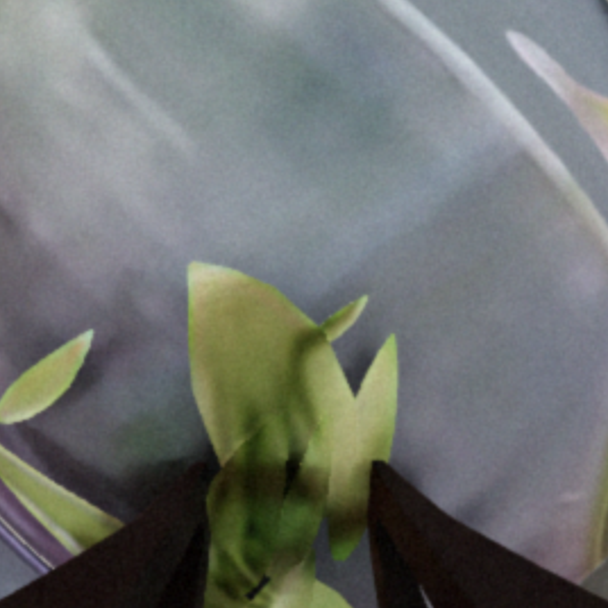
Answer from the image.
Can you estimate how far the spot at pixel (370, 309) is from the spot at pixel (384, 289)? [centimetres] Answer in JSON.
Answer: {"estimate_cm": 0.7}
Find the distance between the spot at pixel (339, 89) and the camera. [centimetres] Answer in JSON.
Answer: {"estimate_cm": 11.0}
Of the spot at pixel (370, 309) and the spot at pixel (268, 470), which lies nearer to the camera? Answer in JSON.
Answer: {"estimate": "spot at pixel (268, 470)"}
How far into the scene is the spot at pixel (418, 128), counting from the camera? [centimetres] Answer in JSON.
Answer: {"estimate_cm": 11.3}
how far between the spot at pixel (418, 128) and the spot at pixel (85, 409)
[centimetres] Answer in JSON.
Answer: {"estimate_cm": 12.4}
